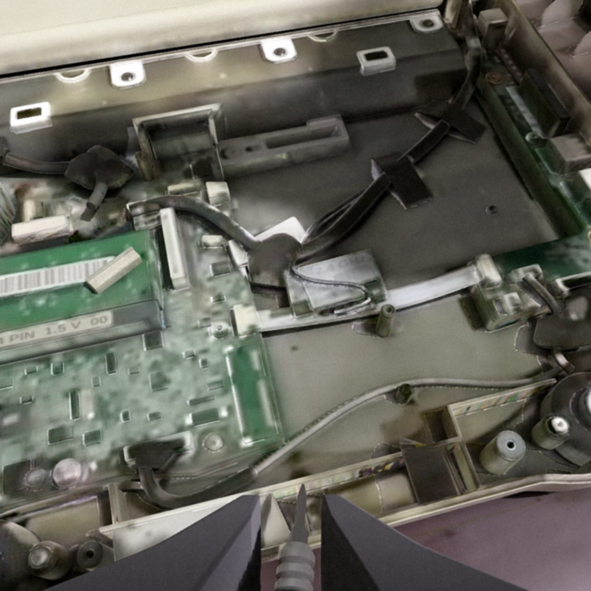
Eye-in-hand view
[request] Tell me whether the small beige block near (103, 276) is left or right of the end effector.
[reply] Left.
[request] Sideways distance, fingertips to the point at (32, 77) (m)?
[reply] Left by 0.10 m.
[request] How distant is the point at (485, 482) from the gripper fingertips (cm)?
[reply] Approximately 9 cm.
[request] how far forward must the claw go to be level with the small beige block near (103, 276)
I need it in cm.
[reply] Approximately 9 cm.
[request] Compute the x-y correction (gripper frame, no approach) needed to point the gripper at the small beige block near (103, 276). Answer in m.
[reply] Left by 0.06 m, then up by 0.03 m.
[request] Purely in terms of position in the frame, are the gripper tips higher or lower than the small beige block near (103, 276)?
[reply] Lower.
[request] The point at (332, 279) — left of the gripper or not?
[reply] No.
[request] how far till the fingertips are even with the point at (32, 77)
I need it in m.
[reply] Approximately 0.15 m.
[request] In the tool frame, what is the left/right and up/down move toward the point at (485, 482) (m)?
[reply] Right by 0.05 m, then down by 0.03 m.
